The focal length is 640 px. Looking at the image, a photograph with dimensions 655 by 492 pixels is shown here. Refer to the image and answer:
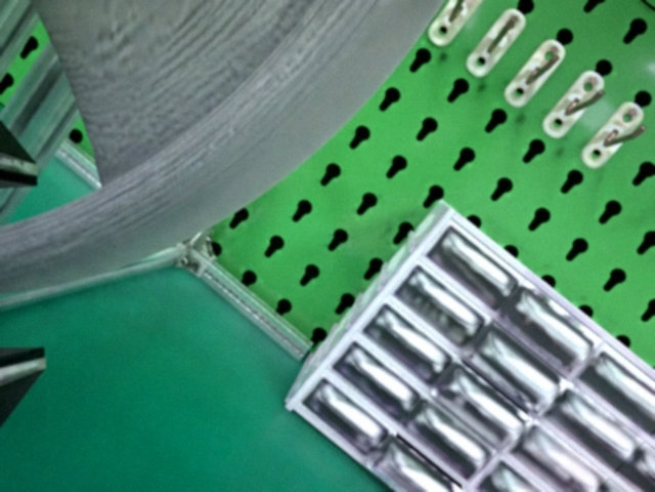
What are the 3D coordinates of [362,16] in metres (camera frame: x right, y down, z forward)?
(0.006, -0.040, 0.111)

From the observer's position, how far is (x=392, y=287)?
531 millimetres

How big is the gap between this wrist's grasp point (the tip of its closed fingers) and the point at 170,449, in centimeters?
26.6

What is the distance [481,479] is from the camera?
54.2cm

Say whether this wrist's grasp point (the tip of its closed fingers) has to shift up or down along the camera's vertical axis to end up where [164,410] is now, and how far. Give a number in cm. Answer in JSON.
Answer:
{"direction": "down", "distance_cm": 10.5}

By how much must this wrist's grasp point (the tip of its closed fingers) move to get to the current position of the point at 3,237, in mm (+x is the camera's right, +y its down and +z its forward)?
(18, -7, -31)

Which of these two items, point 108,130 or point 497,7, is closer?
point 108,130

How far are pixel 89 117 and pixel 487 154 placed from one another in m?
0.557

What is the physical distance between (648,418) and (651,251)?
205mm

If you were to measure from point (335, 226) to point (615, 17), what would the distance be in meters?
0.350

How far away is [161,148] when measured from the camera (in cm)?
15.6

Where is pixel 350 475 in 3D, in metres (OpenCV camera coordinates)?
(0.019, 0.190, 0.532)

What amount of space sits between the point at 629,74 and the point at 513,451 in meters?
0.388

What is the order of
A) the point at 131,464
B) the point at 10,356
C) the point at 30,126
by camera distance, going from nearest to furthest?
the point at 10,356
the point at 30,126
the point at 131,464

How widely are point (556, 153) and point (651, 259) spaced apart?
147 mm

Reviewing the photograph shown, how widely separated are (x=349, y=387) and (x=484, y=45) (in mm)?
368

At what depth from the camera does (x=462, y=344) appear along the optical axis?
1.741 feet

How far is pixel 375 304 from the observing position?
535 mm

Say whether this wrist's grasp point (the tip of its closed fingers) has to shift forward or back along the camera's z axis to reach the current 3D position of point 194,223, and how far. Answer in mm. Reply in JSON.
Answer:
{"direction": "back", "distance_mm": 26}

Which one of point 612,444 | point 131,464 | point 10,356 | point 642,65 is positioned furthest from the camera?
point 642,65

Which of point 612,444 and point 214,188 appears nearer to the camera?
point 214,188

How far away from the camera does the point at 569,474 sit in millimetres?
520

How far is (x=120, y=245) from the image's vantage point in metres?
0.130

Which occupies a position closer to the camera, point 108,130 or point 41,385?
point 108,130

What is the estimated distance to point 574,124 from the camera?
65.1 centimetres

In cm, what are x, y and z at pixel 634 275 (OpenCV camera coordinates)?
(31.7, 3.0, 66.2)

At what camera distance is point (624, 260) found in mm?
661
